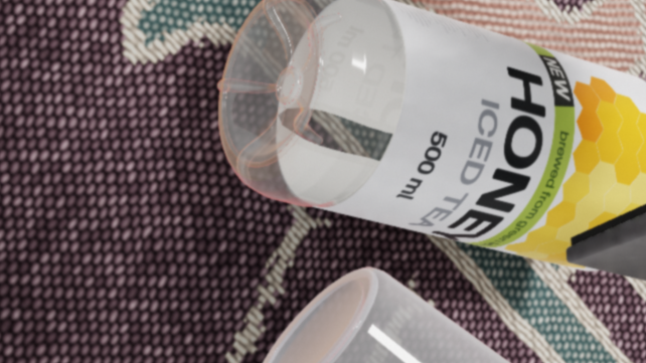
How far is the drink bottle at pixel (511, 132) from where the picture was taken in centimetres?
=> approximately 54.8 centimeters
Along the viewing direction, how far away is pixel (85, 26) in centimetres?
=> approximately 54.6 centimeters
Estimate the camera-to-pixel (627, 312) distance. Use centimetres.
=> approximately 63.8 centimeters
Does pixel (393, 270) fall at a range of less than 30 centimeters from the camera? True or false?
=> false
